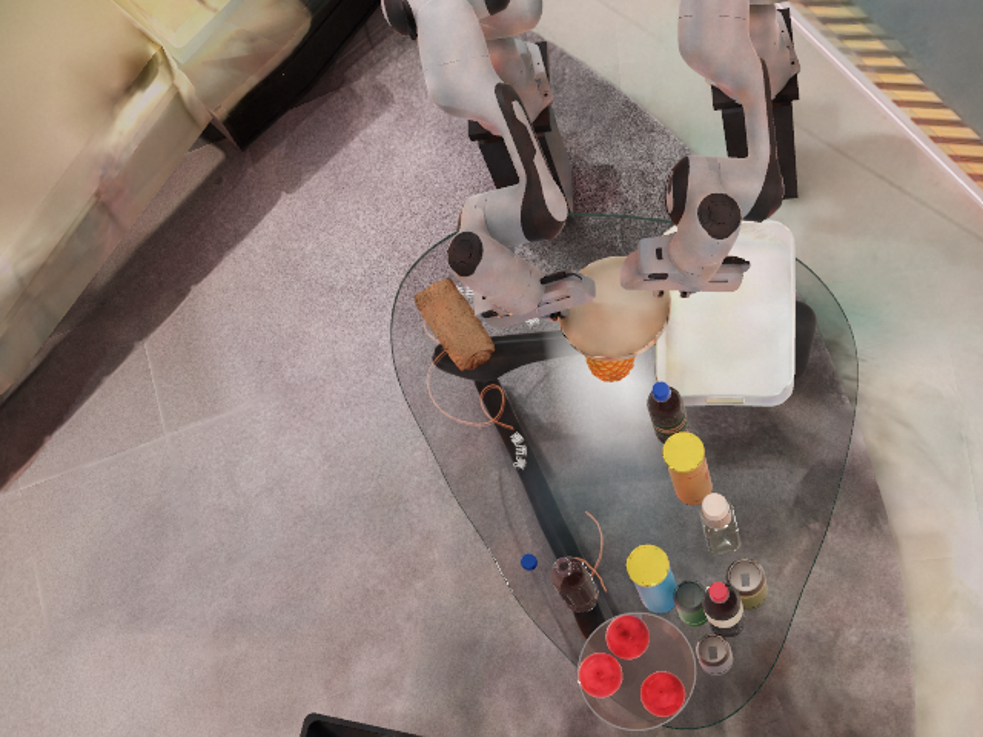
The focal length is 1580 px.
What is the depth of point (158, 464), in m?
3.563
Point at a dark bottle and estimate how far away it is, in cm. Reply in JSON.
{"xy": [671, 412], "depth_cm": 276.9}
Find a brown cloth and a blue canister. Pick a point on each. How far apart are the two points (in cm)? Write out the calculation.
Brown cloth: at (467, 330), depth ≈ 305.2 cm
Blue canister: at (639, 564), depth ≈ 264.8 cm
Offset across the image ≈ 49.6 cm
Depth offset = 305.2 − 264.8 = 40.4 cm
Total distance = √(offset across the image² + depth offset²) = √(49.6² + 40.4²) = 64.0 cm
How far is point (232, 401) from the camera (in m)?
3.586
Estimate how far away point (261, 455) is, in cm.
352.1
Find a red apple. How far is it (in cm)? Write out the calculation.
Location: (632, 642)
Edge pixels: (605, 636), (649, 636)
Size in pixels = 649 − 605 = 44 px
True size ≈ 7.7 cm
Depth = focal length × true size / size in pixels = 1580 × 7.7 / 44 = 276.5 cm
